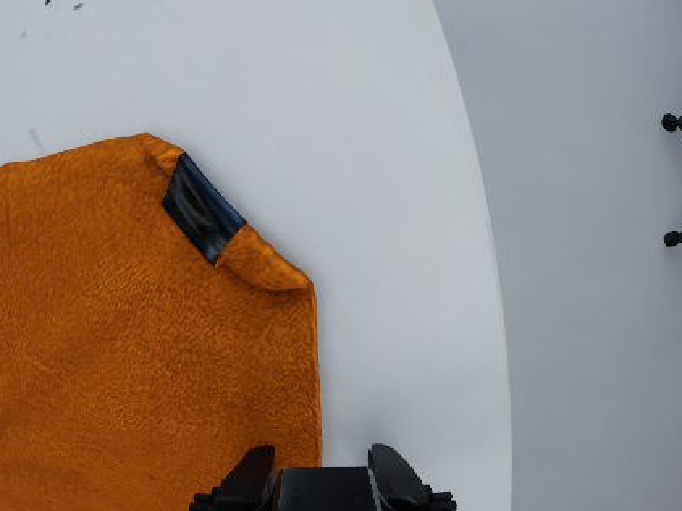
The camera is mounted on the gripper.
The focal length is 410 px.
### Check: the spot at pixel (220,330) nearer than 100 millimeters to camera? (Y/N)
N

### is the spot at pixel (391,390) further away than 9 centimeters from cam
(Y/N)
Y

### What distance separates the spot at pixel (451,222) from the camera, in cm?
18.0 centimeters

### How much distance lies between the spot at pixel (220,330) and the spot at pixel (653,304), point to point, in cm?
131.2 centimeters

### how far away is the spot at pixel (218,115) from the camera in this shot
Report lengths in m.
0.170 meters

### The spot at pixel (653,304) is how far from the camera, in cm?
98.9 centimeters

